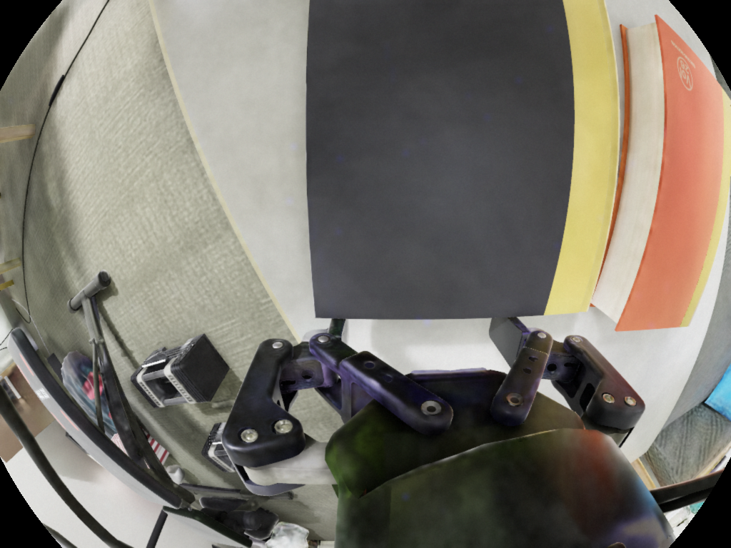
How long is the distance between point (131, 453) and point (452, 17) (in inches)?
50.92

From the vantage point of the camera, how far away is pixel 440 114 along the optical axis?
96mm

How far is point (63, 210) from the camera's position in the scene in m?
0.581

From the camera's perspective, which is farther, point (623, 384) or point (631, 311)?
point (631, 311)

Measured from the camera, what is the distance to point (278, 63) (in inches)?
4.92

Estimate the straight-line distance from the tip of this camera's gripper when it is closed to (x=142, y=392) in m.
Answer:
0.965

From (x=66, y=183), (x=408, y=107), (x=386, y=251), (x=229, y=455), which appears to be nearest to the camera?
(x=229, y=455)

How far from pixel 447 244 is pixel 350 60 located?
0.286ft

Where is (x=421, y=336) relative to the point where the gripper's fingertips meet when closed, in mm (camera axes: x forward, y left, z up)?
(22, -6, -22)

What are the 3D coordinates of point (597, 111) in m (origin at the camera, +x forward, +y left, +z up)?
(0.089, -0.115, 0.080)

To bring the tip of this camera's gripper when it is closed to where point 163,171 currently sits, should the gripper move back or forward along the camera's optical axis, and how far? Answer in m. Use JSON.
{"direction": "forward", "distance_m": 0.387}

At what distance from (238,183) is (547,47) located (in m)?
0.183

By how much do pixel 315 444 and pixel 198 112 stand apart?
18.7cm

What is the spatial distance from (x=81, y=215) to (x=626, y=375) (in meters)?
1.374

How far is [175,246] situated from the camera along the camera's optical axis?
63.6cm

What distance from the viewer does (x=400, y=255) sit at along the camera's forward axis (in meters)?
0.120

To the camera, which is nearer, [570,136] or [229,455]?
[229,455]

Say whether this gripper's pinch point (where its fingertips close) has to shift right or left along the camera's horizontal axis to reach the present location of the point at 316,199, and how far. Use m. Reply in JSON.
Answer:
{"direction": "left", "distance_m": 0.053}

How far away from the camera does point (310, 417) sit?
866 mm

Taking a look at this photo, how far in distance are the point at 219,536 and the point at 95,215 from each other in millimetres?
1310

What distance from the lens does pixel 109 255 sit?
0.648 meters

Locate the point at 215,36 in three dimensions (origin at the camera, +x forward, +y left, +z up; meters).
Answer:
(0.114, 0.095, 0.150)

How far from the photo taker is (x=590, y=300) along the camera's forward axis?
13.0 cm

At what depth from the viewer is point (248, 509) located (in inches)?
37.42

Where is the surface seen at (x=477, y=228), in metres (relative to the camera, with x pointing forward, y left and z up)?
(0.114, -0.049, 0.020)

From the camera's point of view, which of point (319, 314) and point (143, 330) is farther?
point (143, 330)

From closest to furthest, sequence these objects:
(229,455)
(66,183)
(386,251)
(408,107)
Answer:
(229,455)
(408,107)
(386,251)
(66,183)
